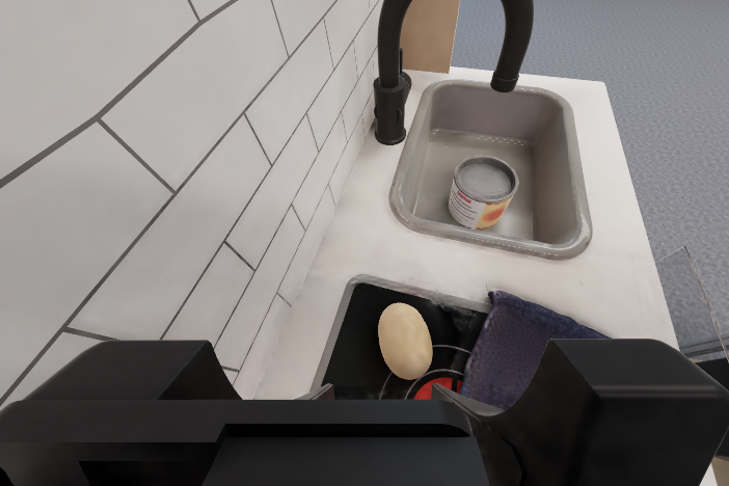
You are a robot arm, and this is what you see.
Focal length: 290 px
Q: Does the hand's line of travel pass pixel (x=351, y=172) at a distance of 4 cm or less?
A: no
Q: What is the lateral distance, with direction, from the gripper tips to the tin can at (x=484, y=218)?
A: 10.8 cm right
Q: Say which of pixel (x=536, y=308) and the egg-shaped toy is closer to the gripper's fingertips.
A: the egg-shaped toy
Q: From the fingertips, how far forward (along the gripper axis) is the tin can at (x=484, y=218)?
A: 18.6 cm
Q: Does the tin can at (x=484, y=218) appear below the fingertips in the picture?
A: no
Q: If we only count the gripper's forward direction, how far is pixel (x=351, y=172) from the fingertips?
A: 19.3 cm
